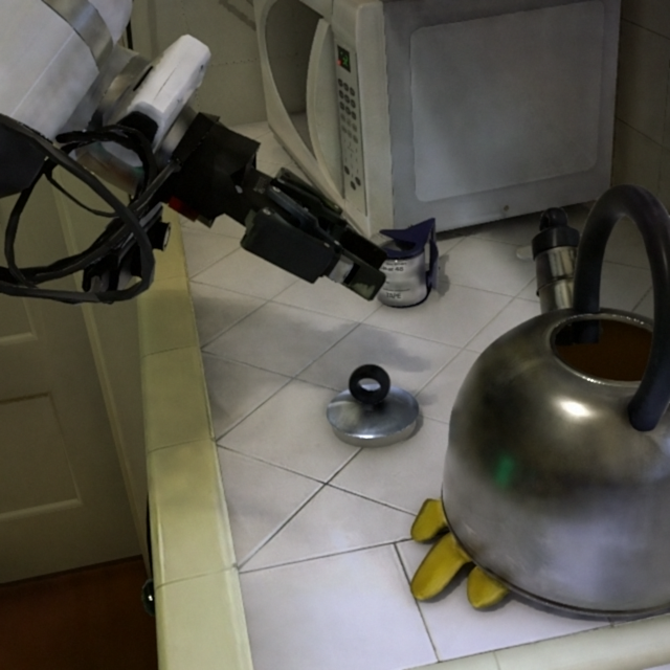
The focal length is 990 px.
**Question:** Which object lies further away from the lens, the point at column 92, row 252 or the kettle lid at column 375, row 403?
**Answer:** The kettle lid at column 375, row 403.

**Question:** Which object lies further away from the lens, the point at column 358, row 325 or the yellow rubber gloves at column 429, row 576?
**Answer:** The point at column 358, row 325.

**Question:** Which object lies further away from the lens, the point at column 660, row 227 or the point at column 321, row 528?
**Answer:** The point at column 321, row 528.

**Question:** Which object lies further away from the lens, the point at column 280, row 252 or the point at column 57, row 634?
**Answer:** The point at column 57, row 634.

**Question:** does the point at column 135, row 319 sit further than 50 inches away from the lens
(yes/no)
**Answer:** yes

